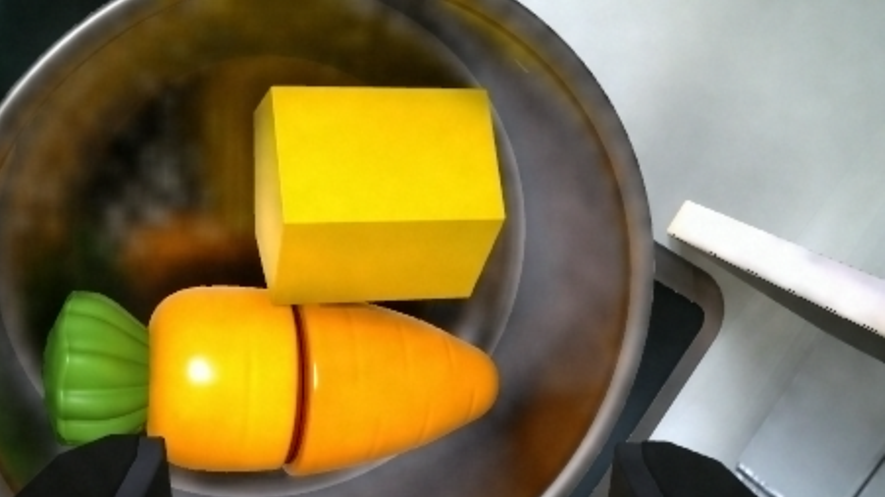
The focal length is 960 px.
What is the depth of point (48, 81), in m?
0.133
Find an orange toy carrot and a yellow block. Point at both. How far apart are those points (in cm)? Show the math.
Orange toy carrot: at (422, 382), depth ≈ 18.9 cm
Yellow block: at (340, 173), depth ≈ 16.6 cm
Offset in the image plane ≈ 3.9 cm
Depth offset = 18.9 − 16.6 = 2.3 cm
Distance = √(offset in the image plane² + depth offset²) = √(3.9² + 2.3²) = 4.5 cm
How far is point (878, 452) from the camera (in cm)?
23.9
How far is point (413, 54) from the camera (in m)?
0.195
